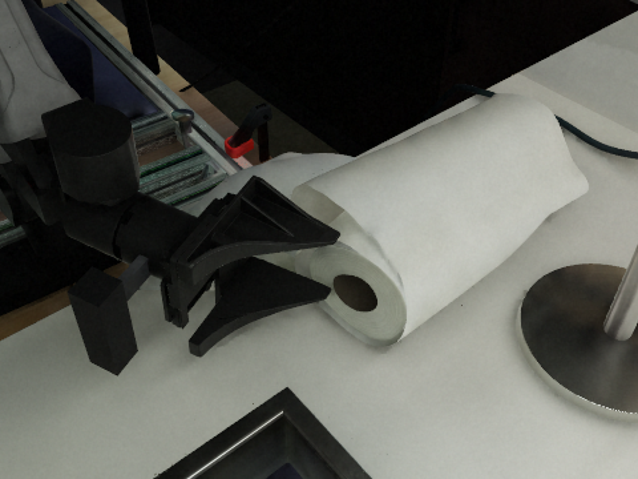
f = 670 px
1. What depth does the camera see the tissue roll near (395, 253) at? Tell me briefly.
Somewhere near 53.3 cm.
2. Say how far the tissue roll near (395, 253) is from the power cord near (620, 152). Tell me briefly.
Looks like 40.1 cm.
3. Could you check which is nearer to the camera, the silver paper towel holder near (628, 322) or point (542, 116)? Answer in a sentence.
The silver paper towel holder near (628, 322) is closer to the camera.
